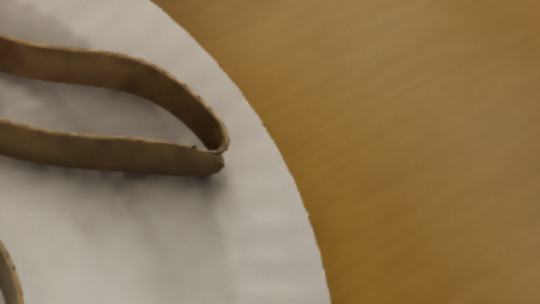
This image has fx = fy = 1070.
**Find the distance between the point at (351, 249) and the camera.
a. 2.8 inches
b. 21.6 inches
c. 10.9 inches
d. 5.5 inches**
c. 10.9 inches

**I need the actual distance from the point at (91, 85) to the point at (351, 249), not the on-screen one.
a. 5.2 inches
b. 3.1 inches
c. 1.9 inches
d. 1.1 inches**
b. 3.1 inches

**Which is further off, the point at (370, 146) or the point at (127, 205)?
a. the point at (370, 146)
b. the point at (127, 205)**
a. the point at (370, 146)

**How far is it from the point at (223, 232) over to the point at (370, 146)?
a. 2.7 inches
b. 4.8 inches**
a. 2.7 inches

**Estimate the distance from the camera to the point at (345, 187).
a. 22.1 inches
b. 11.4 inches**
b. 11.4 inches

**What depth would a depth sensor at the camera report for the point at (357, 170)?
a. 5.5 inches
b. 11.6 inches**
b. 11.6 inches

